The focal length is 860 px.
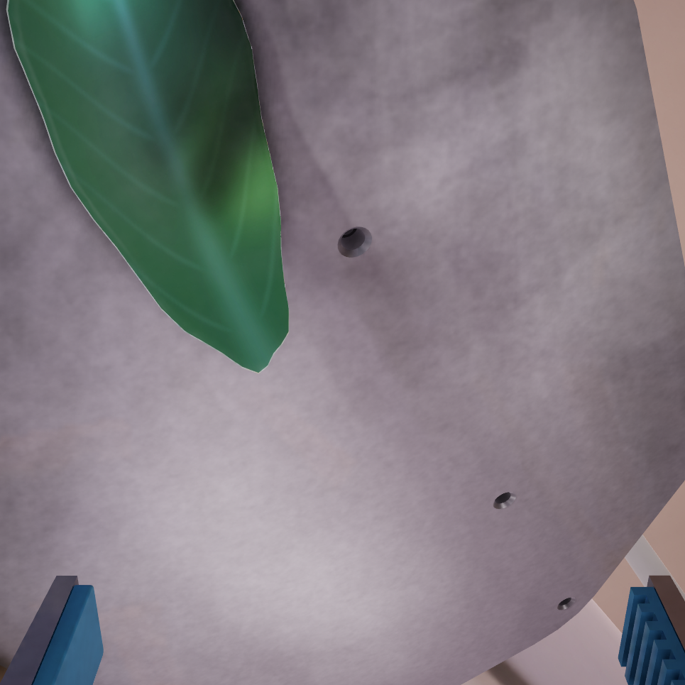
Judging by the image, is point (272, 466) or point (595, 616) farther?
point (595, 616)

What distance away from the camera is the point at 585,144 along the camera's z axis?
30.5cm

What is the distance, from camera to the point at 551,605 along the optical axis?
529 mm

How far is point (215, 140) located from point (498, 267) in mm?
131

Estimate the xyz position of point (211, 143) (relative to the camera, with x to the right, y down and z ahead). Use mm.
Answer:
(-38, -58, 247)

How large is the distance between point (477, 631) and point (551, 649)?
0.143 m

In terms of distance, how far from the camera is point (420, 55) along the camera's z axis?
0.262m

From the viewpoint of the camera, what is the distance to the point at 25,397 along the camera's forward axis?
11.72 inches

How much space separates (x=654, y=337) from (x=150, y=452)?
22.8cm

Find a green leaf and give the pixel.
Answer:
(133, 113)

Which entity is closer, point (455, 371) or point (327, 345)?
point (327, 345)

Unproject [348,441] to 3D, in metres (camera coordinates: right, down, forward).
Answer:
(0.002, 0.043, 0.368)

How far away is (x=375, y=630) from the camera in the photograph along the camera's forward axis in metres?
0.479

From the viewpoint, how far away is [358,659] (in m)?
0.494

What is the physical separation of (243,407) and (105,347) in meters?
0.063

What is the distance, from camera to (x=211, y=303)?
250 millimetres

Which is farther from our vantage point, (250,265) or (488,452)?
(488,452)

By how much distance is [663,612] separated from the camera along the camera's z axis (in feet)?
0.455
